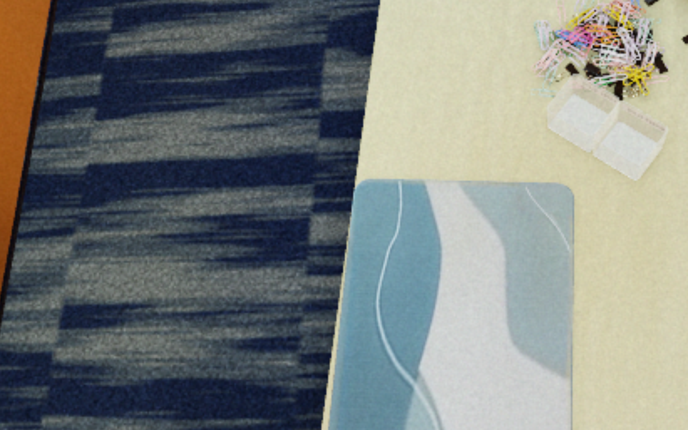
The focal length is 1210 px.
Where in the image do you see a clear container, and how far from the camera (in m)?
(601,129), 1.636 m

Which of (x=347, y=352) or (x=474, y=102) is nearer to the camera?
(x=347, y=352)

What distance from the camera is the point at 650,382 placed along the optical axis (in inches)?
60.67

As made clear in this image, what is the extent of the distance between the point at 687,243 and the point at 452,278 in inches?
12.04

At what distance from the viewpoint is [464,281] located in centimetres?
161.9

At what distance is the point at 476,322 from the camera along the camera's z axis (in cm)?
159.6

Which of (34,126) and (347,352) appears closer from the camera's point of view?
(347,352)

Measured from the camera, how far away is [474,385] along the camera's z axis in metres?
1.564

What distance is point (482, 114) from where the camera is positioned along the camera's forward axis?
5.624 ft

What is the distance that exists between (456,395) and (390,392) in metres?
0.083

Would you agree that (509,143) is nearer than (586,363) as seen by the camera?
No

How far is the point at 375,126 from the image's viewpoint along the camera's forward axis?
1.728 m

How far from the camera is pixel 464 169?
1.685 metres

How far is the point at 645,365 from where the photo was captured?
5.084 ft

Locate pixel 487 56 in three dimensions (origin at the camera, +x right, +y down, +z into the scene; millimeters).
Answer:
(207, -229, 1750)

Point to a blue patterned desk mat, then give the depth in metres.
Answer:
(471, 350), 1.582 metres

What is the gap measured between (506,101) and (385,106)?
170 mm

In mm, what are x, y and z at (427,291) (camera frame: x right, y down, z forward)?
(110, 101, 1620)

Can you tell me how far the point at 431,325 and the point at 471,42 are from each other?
1.415ft
